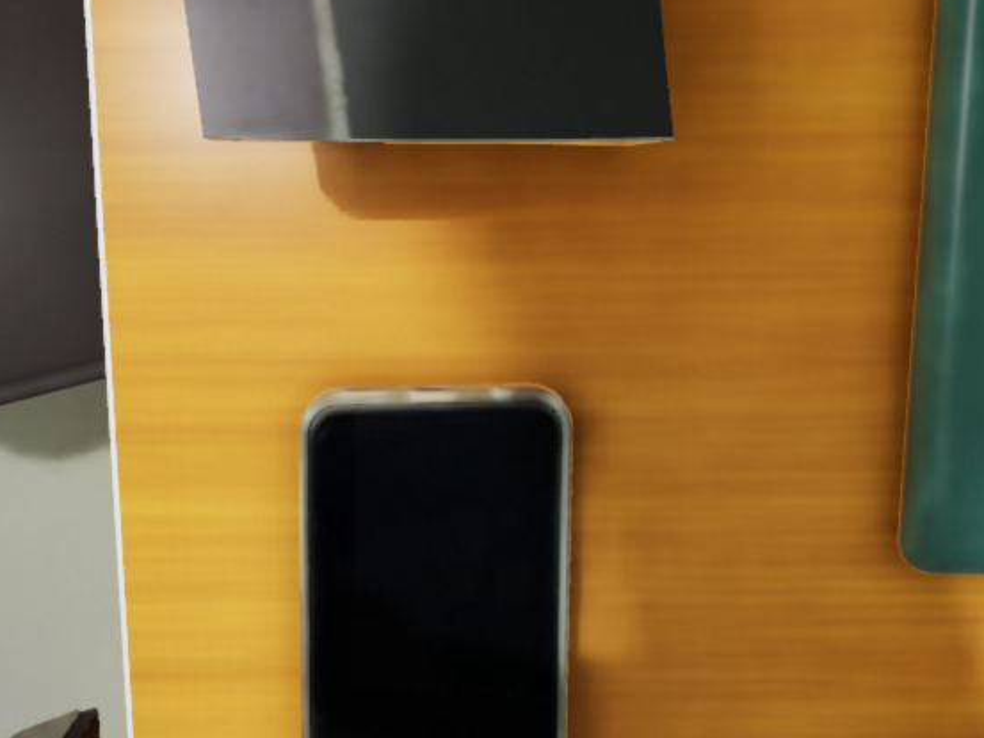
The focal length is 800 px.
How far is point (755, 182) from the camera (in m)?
0.231
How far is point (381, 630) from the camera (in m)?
0.230
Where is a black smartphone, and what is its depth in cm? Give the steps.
Pixel: (404, 633)
Edge pixels: (300, 603), (569, 603)
Apparent size = 569 - 300 = 269 px
Physical size ≈ 7.7 cm
Depth = focal length * physical size / apparent size = 800 * 7.7 / 269 = 22.9 cm
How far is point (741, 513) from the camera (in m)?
0.242
